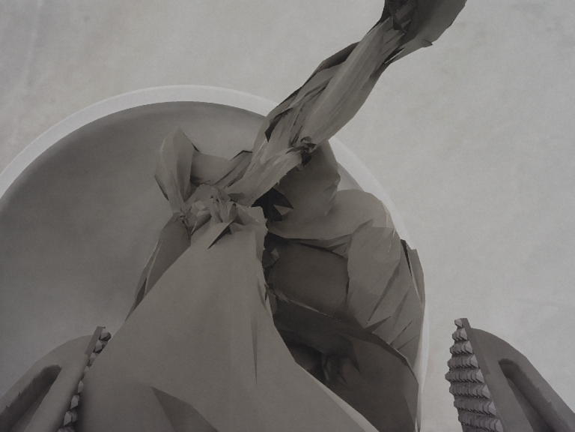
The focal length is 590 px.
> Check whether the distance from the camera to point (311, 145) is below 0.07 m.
Nope.
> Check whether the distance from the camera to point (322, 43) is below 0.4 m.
Nope.
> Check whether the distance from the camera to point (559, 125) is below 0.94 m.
Yep.
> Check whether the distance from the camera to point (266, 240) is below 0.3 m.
Yep.
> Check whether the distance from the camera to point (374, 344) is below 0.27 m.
Yep.
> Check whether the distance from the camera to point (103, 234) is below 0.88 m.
Yep.
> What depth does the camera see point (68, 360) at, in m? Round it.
About 0.08 m.
